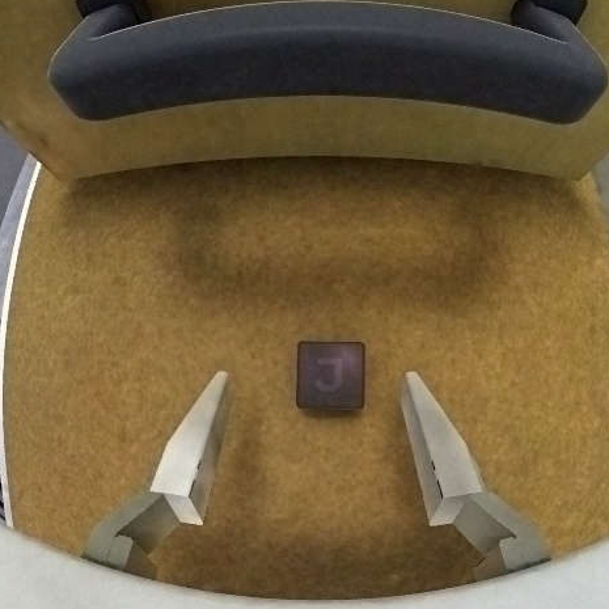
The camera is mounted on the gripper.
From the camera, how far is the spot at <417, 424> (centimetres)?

11.5cm or so.

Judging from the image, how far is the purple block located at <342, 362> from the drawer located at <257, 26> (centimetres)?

13.5cm or so.

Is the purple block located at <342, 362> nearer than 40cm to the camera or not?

Yes.

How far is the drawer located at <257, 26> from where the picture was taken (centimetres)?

The camera is 6.7cm from the drawer located at <257, 26>.

